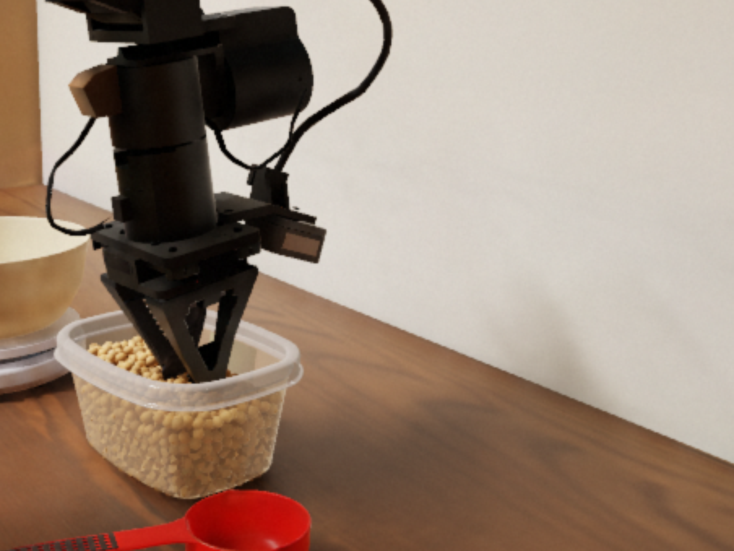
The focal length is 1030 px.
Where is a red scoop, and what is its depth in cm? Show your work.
Position in the image: (270, 543)
Endpoints: (56, 540), (309, 540)
Size in the image = 309 − 56 = 253 px
Real size ≈ 12.3 cm
Distance from the camera = focal length × real size / size in the image = 1030 × 12.3 / 253 = 50.1 cm
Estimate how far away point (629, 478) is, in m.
0.632
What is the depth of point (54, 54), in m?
1.598
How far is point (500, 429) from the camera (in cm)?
70.5
